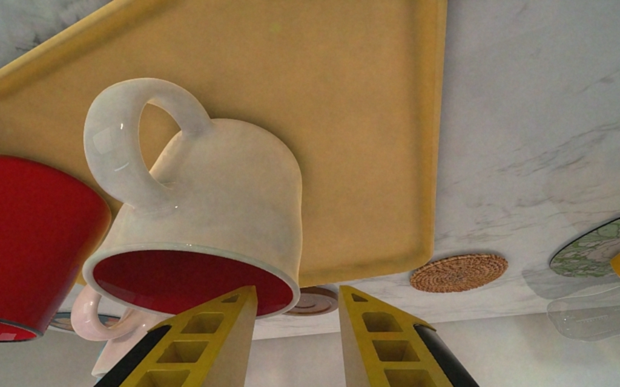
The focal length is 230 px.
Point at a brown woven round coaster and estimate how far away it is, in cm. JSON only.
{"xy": [451, 276], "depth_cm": 29.0}
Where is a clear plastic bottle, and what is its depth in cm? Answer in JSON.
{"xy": [599, 320], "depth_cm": 31.3}
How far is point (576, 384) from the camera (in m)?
0.370
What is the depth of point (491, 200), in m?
0.189
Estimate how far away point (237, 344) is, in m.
0.081
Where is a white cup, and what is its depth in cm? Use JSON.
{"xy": [209, 190], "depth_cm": 8.6}
